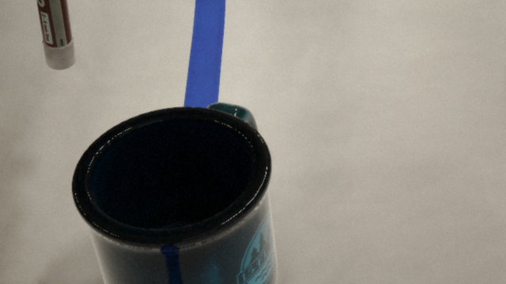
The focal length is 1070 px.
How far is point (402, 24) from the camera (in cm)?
78.7
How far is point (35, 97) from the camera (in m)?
0.764
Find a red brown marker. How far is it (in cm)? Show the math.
Location: (59, 48)
Opposite edges: (42, 36), (71, 31)
Apparent size = sqrt((71 - 42)^2 + (36 - 31)^2) = 29 px
Actual size: about 1.7 cm
Depth = focal length * actual size / apparent size = 1070 * 1.7 / 29 = 62.7 cm
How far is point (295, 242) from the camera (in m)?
0.630
